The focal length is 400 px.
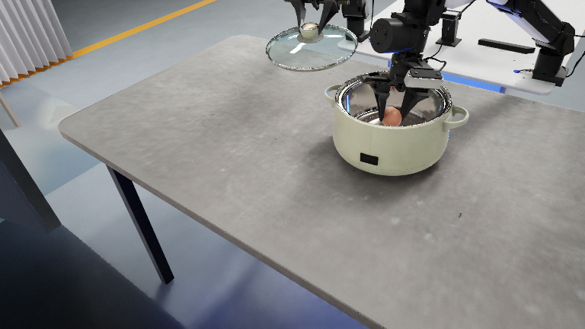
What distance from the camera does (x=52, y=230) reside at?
1851 mm

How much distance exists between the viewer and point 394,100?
941 millimetres

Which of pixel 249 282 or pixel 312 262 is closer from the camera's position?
pixel 312 262

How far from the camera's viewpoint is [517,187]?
0.78m

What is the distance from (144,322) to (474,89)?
1349mm

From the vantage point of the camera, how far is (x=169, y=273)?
1.55 m

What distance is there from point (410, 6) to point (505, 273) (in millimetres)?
494

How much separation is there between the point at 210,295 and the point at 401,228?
1.02 metres

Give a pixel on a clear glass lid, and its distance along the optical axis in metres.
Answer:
(339, 40), 0.985 metres

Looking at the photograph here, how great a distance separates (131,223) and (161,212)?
0.14m

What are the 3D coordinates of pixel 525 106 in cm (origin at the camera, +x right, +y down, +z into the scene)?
(58.8, -14.7, 100.3)

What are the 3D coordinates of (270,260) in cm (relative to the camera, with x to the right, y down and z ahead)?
(-3.9, 16.7, 69.4)

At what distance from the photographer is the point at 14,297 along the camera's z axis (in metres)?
1.58

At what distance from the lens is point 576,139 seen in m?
0.88

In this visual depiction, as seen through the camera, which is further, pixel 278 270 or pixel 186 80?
pixel 186 80

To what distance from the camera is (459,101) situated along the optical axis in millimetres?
1044

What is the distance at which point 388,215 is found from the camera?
2.463 ft

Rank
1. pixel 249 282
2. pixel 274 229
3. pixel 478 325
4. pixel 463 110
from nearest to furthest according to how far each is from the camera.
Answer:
pixel 478 325 < pixel 274 229 < pixel 463 110 < pixel 249 282
